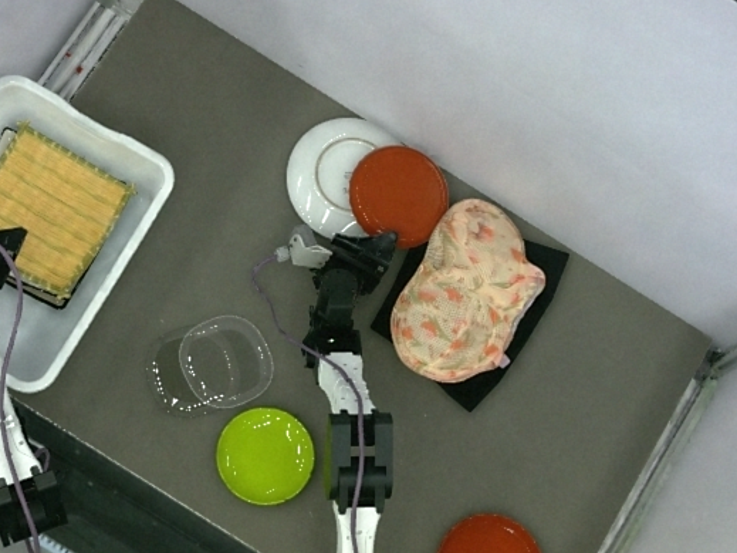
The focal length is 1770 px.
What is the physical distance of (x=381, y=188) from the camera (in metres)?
2.87

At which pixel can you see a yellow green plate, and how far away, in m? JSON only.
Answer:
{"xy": [254, 444], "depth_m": 2.775}

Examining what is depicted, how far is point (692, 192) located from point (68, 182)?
97.8 centimetres

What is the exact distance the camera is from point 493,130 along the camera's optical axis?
8.938 feet

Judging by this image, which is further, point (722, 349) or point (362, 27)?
point (722, 349)

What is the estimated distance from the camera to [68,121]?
2745 mm

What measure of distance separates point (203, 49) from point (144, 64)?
0.10m

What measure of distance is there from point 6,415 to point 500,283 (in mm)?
906

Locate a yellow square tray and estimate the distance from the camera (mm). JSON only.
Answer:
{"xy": [37, 176], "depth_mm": 2799}

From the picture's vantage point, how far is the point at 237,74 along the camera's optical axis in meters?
2.93

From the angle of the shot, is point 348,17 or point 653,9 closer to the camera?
point 653,9

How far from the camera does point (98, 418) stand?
9.028 ft

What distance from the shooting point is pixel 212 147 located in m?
2.90

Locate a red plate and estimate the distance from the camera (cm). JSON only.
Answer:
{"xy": [409, 205], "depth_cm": 287.9}

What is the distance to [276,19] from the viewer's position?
2.81 m

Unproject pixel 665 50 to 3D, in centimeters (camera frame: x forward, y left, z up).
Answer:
(224.7, -37.8, 28.7)

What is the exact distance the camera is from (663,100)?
2.36 m

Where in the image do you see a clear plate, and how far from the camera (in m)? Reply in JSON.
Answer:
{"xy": [166, 360], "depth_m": 2.776}

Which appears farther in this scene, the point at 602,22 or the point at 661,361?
the point at 661,361

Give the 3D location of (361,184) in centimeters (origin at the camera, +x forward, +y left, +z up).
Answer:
(286.0, 1.2, 15.0)

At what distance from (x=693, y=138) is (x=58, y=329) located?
1.04 metres
